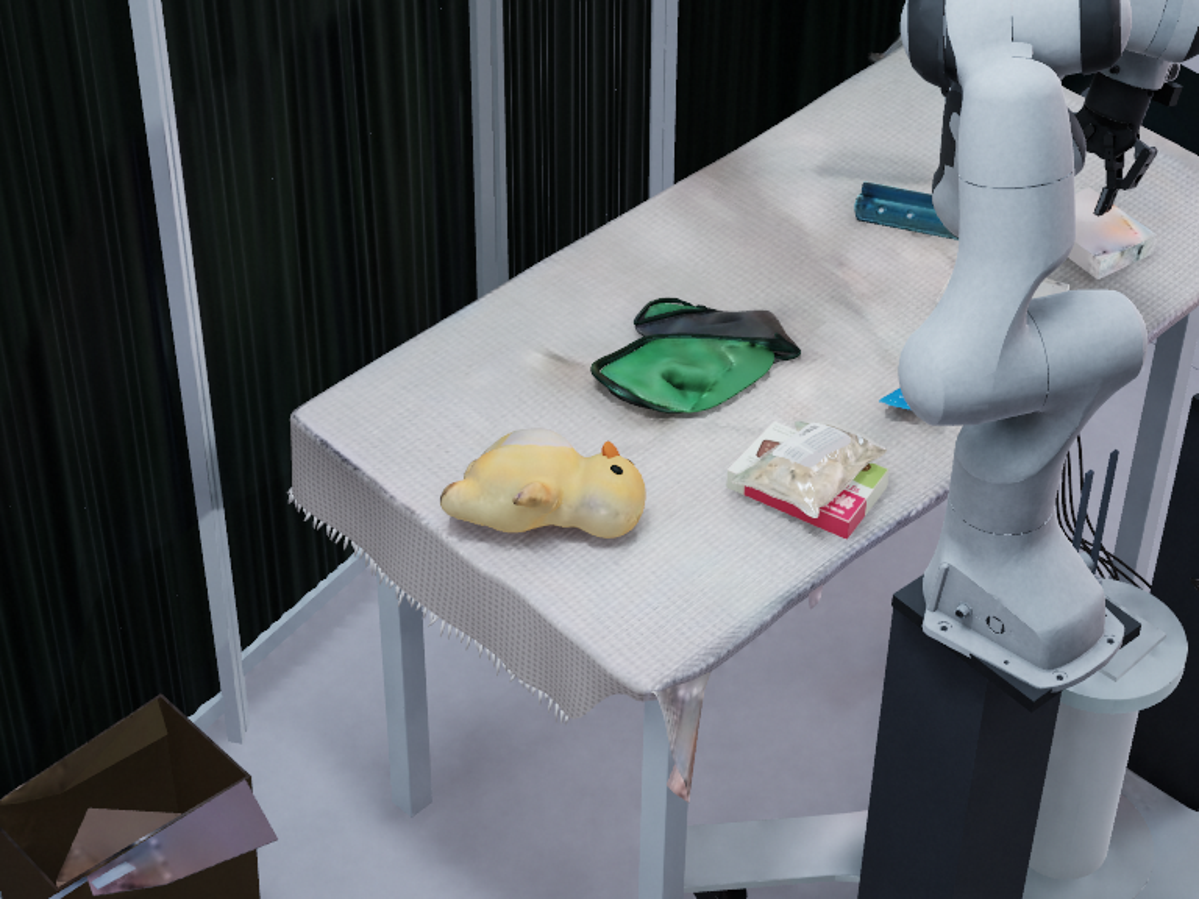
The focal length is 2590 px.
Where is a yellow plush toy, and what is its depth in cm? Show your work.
Position in the image: (565, 483)
Opposite edges: (463, 476), (644, 487)
Apparent span = sqrt((644 - 463)^2 + (487 - 476)^2) = 181 px
Physical span ≈ 19.8 cm
Distance from the camera = focal length * physical span / apparent span = 2590 * 19.8 / 181 = 283.3 cm
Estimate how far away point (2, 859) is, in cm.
316.1
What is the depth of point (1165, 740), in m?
3.380
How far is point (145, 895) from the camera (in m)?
3.174
